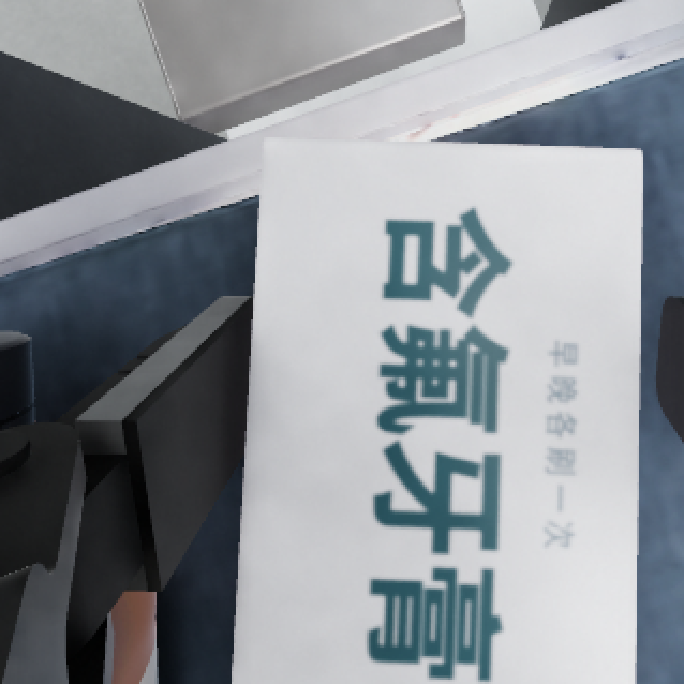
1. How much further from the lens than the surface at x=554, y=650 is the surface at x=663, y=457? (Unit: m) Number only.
0.031
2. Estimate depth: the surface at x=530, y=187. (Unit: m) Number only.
0.066
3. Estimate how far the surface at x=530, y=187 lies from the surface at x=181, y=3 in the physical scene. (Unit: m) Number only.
0.148
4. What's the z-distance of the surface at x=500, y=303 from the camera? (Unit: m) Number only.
0.071
